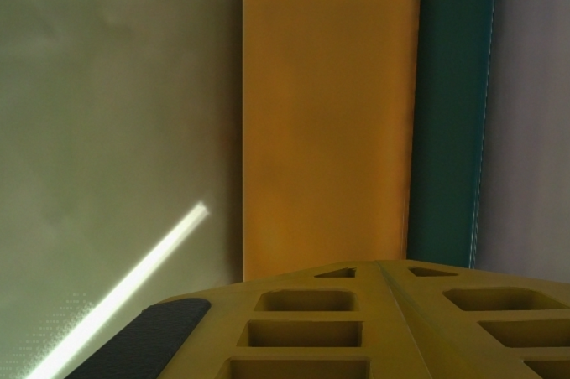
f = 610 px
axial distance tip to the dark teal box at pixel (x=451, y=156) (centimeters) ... 4
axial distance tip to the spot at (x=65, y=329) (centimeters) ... 4
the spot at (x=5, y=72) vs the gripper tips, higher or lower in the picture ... higher
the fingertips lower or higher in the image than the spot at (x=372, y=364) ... higher
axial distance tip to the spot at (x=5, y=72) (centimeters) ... 5
